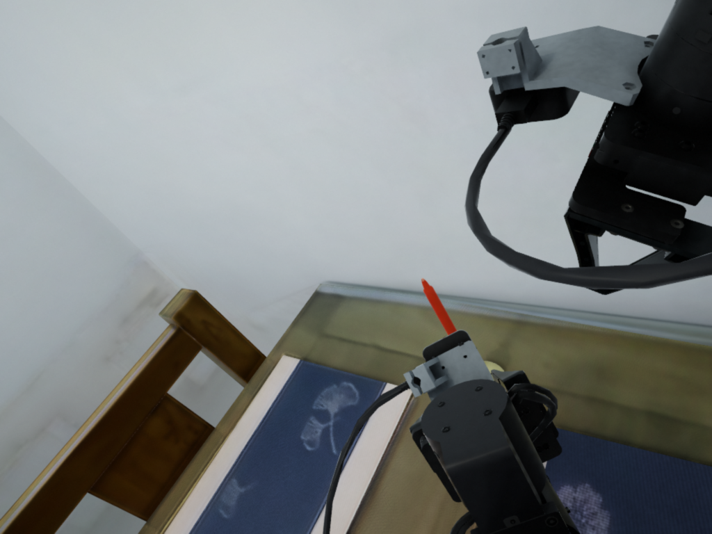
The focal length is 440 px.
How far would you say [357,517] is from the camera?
21.55 inches

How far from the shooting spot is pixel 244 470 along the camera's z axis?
2.231 ft

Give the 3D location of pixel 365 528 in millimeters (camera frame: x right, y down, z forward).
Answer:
(11, 320, 534)

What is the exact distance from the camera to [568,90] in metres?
0.238

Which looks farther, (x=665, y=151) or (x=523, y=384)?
(x=523, y=384)

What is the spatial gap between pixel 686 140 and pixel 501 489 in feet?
0.626

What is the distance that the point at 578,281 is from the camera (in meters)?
0.123

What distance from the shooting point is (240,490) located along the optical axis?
65.6cm

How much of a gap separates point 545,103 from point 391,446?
0.491 m

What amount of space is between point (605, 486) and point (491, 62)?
436 millimetres

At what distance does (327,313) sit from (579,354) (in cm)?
46.4

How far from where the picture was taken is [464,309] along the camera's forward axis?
0.707 metres

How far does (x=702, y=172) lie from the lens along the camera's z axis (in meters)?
0.184

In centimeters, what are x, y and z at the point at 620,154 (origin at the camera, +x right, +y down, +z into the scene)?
(12.0, -5.1, 19.7)

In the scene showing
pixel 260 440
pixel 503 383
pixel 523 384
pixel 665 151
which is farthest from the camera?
pixel 260 440

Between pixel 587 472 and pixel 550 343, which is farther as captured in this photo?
pixel 550 343

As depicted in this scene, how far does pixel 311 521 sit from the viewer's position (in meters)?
0.567
